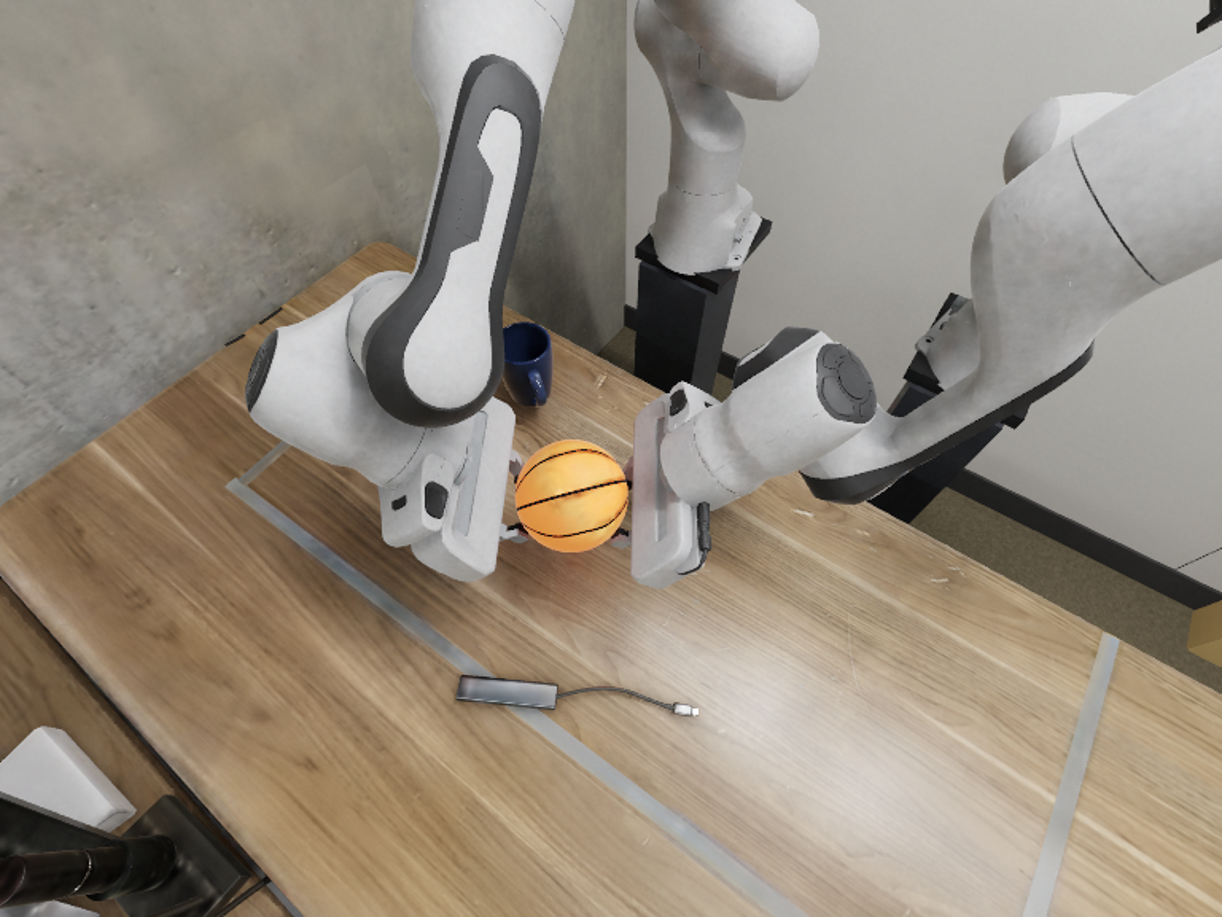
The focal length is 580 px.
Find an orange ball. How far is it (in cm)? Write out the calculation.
Position in the image: (586, 500)
Endpoints: (515, 495), (628, 495)
Apparent size = 628 - 515 = 113 px
True size: about 11.6 cm
Distance from the camera = focal length * true size / apparent size = 580 * 11.6 / 113 = 59.5 cm
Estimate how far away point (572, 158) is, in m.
1.442
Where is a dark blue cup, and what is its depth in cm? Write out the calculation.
Position in the image: (522, 374)
Endpoints: (528, 321), (528, 405)
Apparent size = 405 - 321 = 84 px
True size: about 12.2 cm
Distance from the camera = focal length * true size / apparent size = 580 * 12.2 / 84 = 84.2 cm
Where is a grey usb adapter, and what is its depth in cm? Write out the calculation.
Position in the image: (548, 701)
Endpoints: (458, 687), (556, 697)
Apparent size = sqrt((556 - 458)^2 + (697 - 687)^2) = 99 px
True size: about 11.1 cm
Distance from the camera = focal length * true size / apparent size = 580 * 11.1 / 99 = 65.0 cm
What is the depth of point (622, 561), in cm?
74.9
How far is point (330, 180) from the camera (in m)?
0.961
